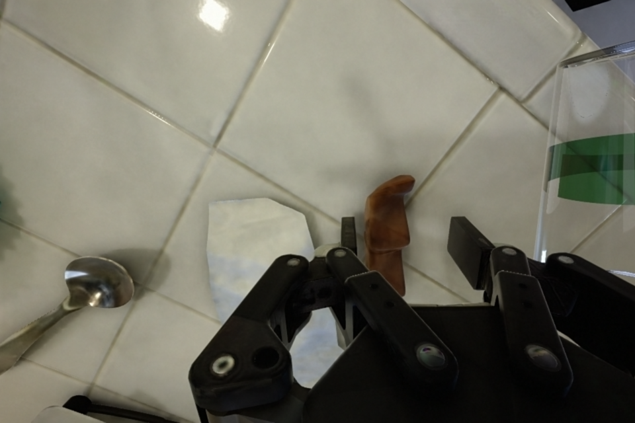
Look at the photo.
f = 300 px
Alignment to the metal spoon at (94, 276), two components please: lateral and vertical.
[1] right 0.194 m and up 0.038 m
[2] right 0.194 m and down 0.038 m
[3] left 0.194 m and up 0.038 m
[4] left 0.194 m and down 0.038 m
[4] left 0.194 m and down 0.038 m
Figure out the three-component gripper-frame offset to the point at (263, 84).
[1] right 0.074 m, down 0.077 m and forward 0.014 m
[2] right 0.074 m, up 0.077 m and forward 0.014 m
[3] left 0.074 m, down 0.077 m and forward 0.014 m
[4] left 0.074 m, up 0.077 m and forward 0.014 m
[4] left 0.074 m, up 0.077 m and forward 0.014 m
Say whether the point at (27, 121) is left of the gripper.
[1] No
[2] Yes
[2] Yes
I need the approach-axis distance from the fingertips to the metal spoon.
0.007 m
you need to point at the point at (27, 121) - up or down in your camera picture?
[1] down
[2] up
[2] up
The point at (27, 121) — depth?
[1] 0.460 m
[2] 0.785 m
[3] 0.158 m
[4] 0.270 m
[3] 0.158 m
